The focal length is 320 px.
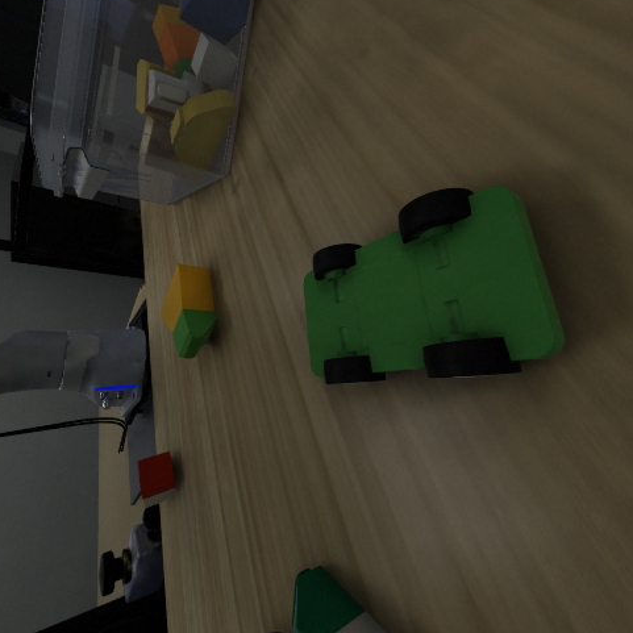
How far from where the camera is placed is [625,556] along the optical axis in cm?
9.8

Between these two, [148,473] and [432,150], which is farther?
[148,473]

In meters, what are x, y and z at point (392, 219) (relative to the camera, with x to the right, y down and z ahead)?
(0.035, -0.048, 0.155)

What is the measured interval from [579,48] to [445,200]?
0.213ft

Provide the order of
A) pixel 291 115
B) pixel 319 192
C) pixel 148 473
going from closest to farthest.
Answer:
pixel 319 192
pixel 291 115
pixel 148 473

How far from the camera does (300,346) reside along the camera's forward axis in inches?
7.81

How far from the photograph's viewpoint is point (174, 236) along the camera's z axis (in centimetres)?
40.8

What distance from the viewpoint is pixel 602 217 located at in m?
0.103

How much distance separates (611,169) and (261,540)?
0.833 feet

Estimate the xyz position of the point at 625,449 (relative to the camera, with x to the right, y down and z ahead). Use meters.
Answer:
(0.081, 0.035, 0.099)

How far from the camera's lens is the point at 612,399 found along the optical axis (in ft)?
0.330

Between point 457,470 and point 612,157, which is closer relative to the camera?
point 612,157

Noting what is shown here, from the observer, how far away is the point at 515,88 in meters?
0.120

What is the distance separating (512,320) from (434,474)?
7.2cm

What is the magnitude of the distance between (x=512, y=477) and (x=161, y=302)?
1.418ft

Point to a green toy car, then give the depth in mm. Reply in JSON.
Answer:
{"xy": [490, 270], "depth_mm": 102}

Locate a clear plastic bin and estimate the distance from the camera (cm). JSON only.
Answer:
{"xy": [134, 61], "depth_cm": 21.2}

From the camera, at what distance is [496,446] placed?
0.120 meters

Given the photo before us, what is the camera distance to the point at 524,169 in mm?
117
